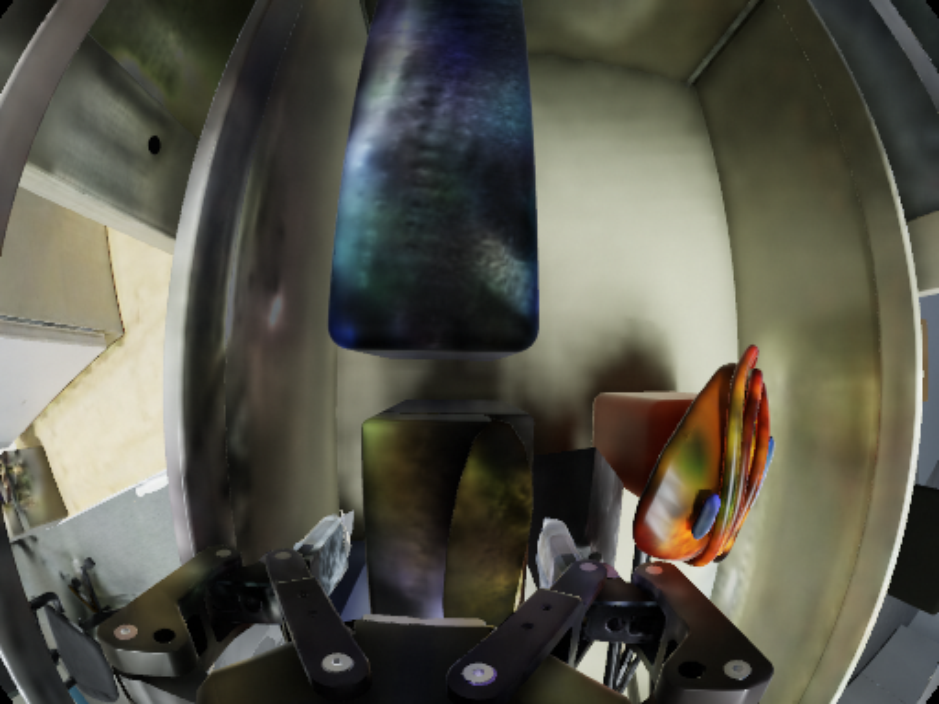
Question: Given the gripper's current pointing direction, how far ahead of the fingertips is pixel [635, 263] in cm? A rough figure will do. Say it as you would aloud.
Answer: Twelve centimetres

Question: Please report the left/right offset of pixel [635, 263] from the gripper. Report lengths in cm. A rough figure will do. Say it as you would aloud.
Answer: Right fourteen centimetres

Question: Along the line the hand is pointing, how far ahead of the fingertips does pixel [743, 241] lie in cm? A rough figure will do. Say it as you would aloud.
Answer: Eleven centimetres

Question: Is pixel [822, 556] less than 40 centimetres from where the fingers end?
Answer: Yes

